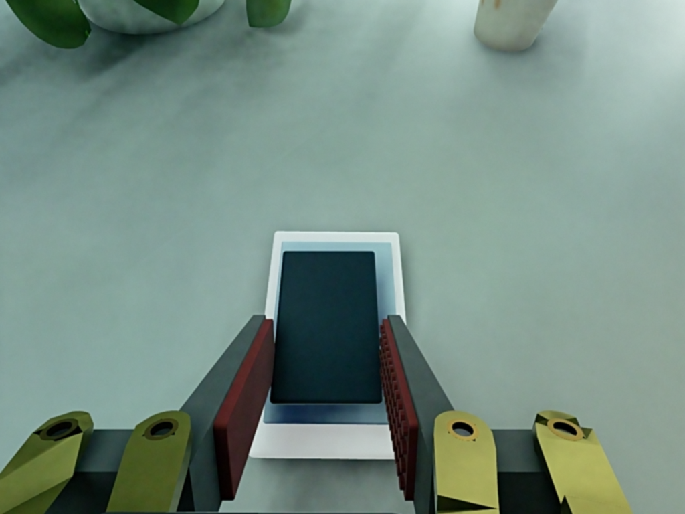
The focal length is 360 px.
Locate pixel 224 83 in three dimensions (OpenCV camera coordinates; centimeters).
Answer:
(-9.5, -13.9, 29.0)

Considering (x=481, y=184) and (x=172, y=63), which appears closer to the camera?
(x=481, y=184)

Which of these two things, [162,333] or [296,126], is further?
[296,126]

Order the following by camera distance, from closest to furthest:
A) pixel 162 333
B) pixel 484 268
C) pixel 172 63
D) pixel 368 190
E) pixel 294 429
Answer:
1. pixel 294 429
2. pixel 162 333
3. pixel 484 268
4. pixel 368 190
5. pixel 172 63

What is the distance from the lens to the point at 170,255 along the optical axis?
0.694 ft

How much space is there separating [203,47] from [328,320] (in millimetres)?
292

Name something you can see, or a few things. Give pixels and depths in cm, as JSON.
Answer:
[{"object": "dark flat rectangle", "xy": [338, 289], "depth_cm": 14.8}]

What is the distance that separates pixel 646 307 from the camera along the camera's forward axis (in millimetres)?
198

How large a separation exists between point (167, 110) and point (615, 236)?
1.045 ft

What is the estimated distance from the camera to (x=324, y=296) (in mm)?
146

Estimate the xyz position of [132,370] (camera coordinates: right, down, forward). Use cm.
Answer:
(-10.4, 5.6, 17.9)

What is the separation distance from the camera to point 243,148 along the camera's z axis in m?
0.254

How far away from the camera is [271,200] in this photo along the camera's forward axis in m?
0.232

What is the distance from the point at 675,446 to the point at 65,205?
1.160ft

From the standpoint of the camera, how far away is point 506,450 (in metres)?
0.071

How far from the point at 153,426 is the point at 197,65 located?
1.025ft

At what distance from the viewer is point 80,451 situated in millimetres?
67

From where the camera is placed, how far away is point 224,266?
20.8cm
